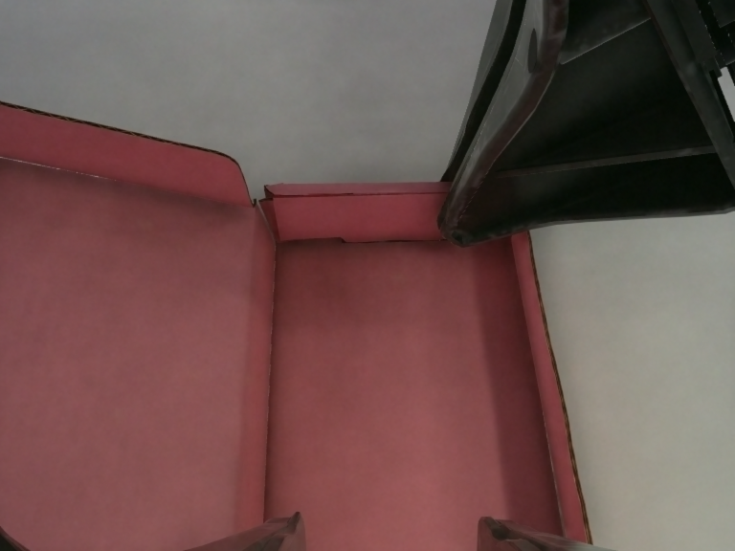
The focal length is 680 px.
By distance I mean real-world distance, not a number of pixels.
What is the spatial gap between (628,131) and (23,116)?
0.459 feet

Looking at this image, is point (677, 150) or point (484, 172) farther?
point (484, 172)

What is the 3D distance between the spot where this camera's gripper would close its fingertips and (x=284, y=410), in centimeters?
8.4

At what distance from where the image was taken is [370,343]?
0.20 meters

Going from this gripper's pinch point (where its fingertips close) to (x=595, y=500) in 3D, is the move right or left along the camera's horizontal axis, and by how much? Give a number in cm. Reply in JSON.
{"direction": "right", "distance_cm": 5.7}

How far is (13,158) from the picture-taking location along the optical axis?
173mm

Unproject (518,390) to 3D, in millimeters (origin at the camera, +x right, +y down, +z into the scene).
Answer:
(43, 33, 193)

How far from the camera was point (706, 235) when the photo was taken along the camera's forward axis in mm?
223

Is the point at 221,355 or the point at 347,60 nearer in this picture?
the point at 221,355

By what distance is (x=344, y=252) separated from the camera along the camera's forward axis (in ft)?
0.71

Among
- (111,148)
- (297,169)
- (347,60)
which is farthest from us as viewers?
(347,60)

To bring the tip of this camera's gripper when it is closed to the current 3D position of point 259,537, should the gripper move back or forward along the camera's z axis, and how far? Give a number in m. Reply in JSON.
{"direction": "back", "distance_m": 0.028}

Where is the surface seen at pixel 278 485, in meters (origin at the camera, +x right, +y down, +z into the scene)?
(-0.023, 0.055, 0.179)

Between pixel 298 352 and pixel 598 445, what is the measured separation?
0.290 ft

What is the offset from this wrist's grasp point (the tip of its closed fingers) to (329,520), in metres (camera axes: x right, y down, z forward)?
(-0.013, 0.028, 0.065)

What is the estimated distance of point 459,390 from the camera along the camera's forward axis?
193 mm

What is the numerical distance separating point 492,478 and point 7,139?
15.0cm

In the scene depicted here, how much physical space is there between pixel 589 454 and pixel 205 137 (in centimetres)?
16.6

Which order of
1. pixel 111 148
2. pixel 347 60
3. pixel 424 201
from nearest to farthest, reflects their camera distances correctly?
pixel 111 148
pixel 424 201
pixel 347 60

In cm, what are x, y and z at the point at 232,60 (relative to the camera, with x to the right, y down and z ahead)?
(-5.3, -8.4, 26.5)

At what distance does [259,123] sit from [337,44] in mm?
51

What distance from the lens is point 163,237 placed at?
18.1cm

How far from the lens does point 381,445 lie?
18.4 centimetres

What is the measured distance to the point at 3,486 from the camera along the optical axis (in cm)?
13.8

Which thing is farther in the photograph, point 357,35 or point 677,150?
point 357,35

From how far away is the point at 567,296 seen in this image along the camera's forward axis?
211mm

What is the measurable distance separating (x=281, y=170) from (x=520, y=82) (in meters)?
0.11
